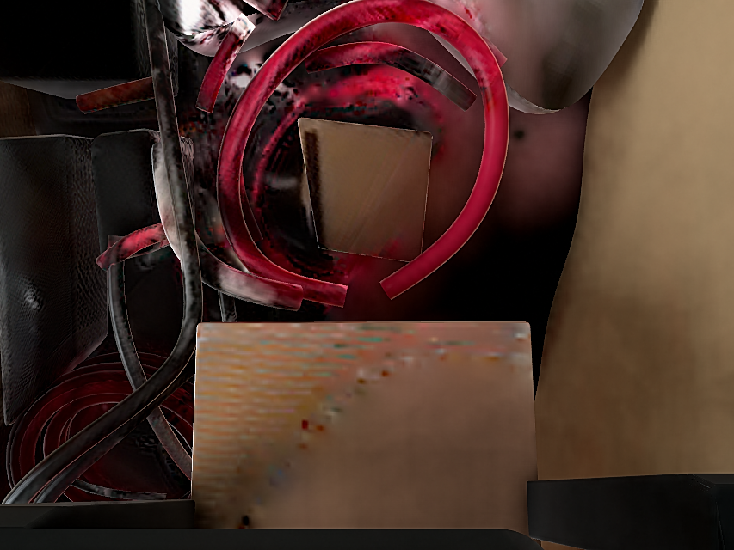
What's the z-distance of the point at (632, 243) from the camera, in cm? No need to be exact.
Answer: 13 centimetres
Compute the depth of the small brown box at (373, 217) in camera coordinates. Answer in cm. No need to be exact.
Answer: 13 centimetres
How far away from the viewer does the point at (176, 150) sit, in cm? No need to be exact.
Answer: 10 centimetres
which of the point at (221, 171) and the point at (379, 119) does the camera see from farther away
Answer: the point at (379, 119)
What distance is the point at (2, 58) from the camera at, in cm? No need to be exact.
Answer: 12 centimetres
